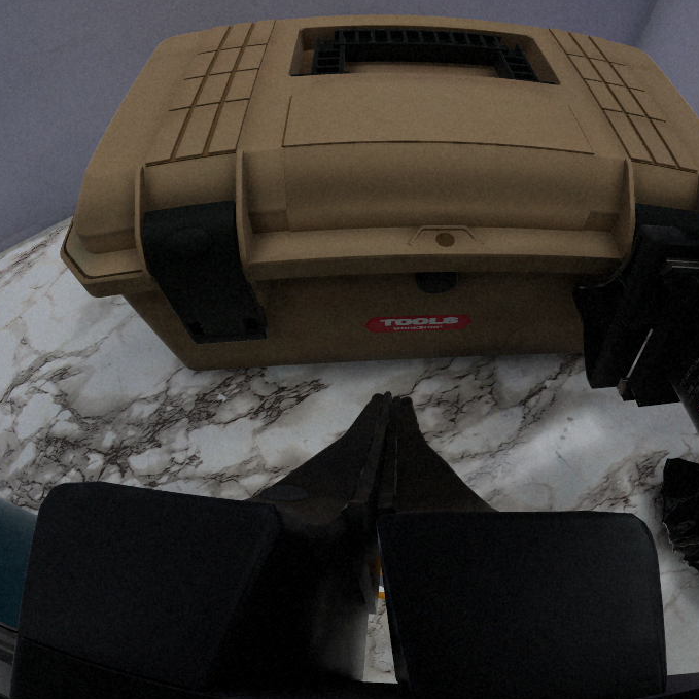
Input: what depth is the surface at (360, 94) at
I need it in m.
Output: Roughly 0.240 m from the viewpoint.
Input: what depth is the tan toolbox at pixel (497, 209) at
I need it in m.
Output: Roughly 0.230 m from the viewpoint.
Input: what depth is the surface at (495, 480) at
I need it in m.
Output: Roughly 0.351 m from the viewpoint.
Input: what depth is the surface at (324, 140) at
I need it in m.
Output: Roughly 0.220 m from the viewpoint.
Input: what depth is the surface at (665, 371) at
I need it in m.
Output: Roughly 0.196 m from the viewpoint.
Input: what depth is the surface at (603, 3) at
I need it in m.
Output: Roughly 0.471 m from the viewpoint.
